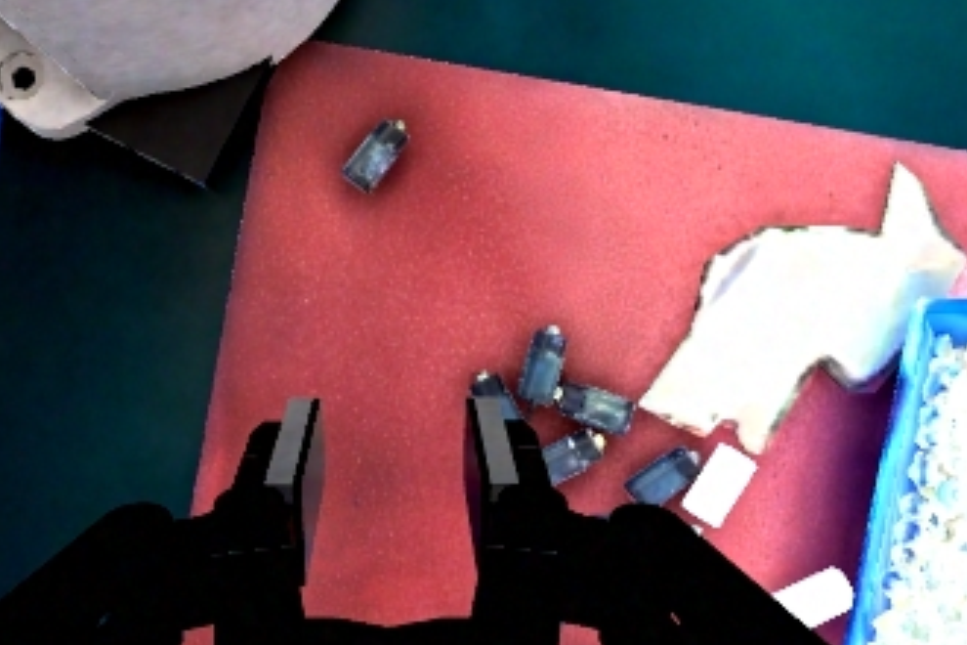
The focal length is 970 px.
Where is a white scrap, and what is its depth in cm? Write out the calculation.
Pixel: (918, 268)
Edge pixels: (841, 385), (952, 234)
Size in pixels = √((952 − 841)² + (385 − 234)²) = 187 px
Real size ≈ 6.4 cm
Distance = focal length × real size ÷ size in pixels = 970 × 6.4 ÷ 187 = 33.2 cm
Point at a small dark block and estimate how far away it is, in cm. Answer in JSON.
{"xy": [651, 491], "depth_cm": 31.6}
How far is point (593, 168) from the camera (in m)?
0.335
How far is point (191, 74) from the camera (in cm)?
32.3
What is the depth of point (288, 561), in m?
0.141
